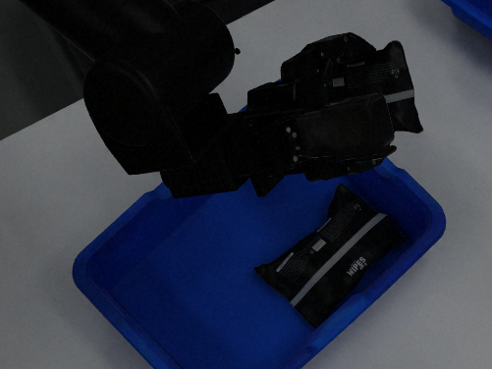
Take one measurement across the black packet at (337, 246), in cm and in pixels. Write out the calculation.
Physical span ≈ 12.9 cm
Opposite edges: (286, 297), (375, 211)
Span in the image = √((375 - 286)² + (297 - 211)²) = 124 px
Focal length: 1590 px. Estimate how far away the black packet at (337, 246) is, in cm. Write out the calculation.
Distance from the camera = focal length · physical span / span in the image = 1590 · 12.9 / 124 = 165.4 cm
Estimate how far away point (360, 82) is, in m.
1.455
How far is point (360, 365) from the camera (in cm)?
161.9
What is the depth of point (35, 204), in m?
1.690
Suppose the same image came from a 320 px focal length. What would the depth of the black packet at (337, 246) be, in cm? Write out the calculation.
Distance from the camera = focal length · physical span / span in the image = 320 · 12.9 / 124 = 33.3 cm
